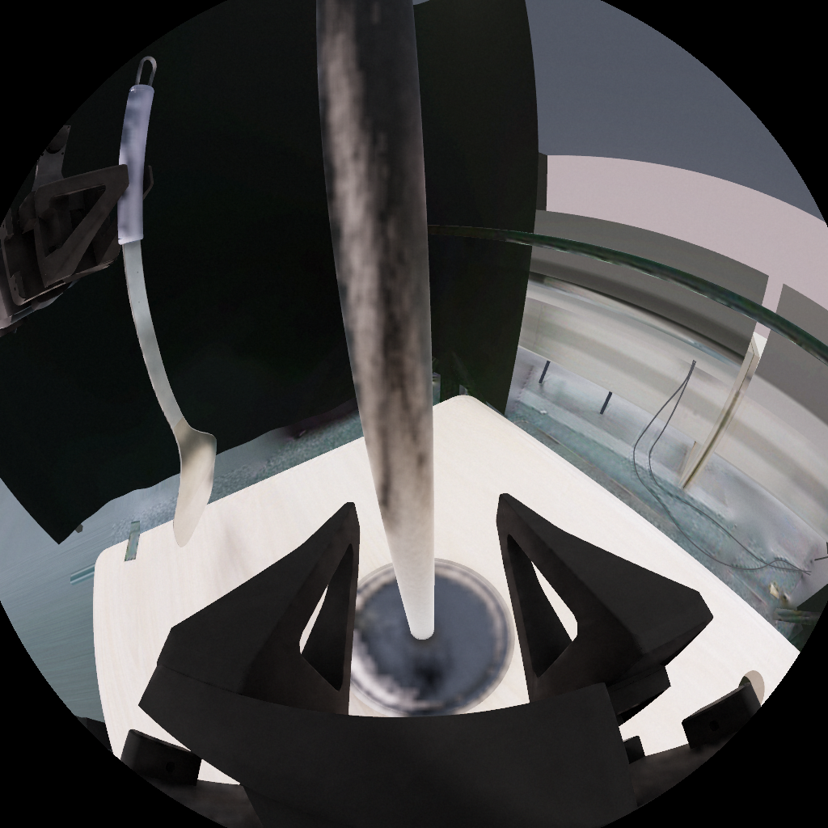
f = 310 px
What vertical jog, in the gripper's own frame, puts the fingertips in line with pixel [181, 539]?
The up/down offset of pixel [181, 539] from the tool axis, in the tool frame, is 0.104 m down.
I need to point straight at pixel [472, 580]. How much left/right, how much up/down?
For a straight-on approach to pixel [472, 580], shift the end effector 0.046 m to the right and 0.152 m down.
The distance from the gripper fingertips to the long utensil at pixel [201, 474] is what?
Straight-line range from the fingertips to the long utensil at pixel [201, 474]: 0.198 m.
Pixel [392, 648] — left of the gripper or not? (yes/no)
yes
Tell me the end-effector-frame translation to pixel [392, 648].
Measured from the fingertips in the gripper's frame, pixel [392, 648] lies 0.020 m to the left, 0.154 m down and 0.008 m forward.
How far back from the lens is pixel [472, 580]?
Pixel [472, 580] sits 0.236 m from the camera.
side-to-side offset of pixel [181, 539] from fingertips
Measured left/right from the fingertips, pixel [181, 539] sits 0.200 m to the left.
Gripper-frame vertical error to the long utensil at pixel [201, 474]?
The up/down move of the end effector in its own frame that lines it up with the long utensil at pixel [201, 474] is 0.054 m down.
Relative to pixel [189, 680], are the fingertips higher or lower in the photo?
The fingertips are higher in the photo.
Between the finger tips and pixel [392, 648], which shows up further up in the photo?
The finger tips are further up in the photo.
